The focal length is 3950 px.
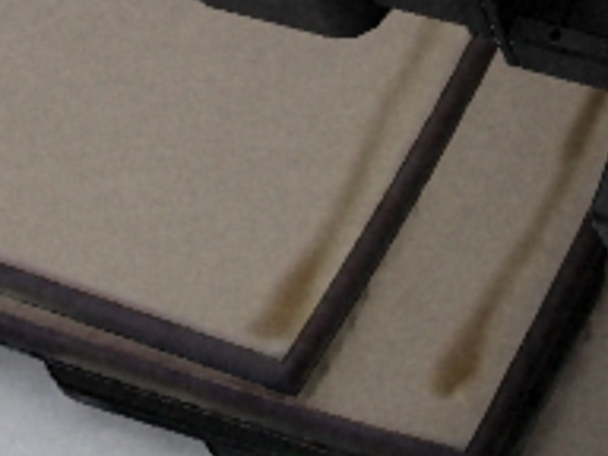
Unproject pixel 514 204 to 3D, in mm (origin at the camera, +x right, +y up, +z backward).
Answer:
(47, 5, -887)

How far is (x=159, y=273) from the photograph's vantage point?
0.890 m

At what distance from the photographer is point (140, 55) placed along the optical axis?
0.924 m

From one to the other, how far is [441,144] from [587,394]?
7.0cm

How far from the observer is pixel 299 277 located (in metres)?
0.884

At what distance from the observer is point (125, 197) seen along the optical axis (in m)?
0.903

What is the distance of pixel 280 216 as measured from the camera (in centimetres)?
89.3

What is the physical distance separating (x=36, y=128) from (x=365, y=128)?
7.8 cm

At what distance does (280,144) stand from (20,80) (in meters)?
0.068

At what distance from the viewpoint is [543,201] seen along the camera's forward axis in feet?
2.904

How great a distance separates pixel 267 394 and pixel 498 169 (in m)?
0.074

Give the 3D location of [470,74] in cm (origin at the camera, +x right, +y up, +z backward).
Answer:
(3.8, 3.5, -90.7)

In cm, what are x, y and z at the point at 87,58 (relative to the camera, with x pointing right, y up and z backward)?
(-5.1, 4.0, -92.7)

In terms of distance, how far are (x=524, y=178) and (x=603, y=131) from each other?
0.021m

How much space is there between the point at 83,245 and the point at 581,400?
0.392ft

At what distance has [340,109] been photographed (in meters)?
0.906

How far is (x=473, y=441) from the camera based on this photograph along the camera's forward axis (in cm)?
85.7

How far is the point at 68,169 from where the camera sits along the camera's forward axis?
911 mm
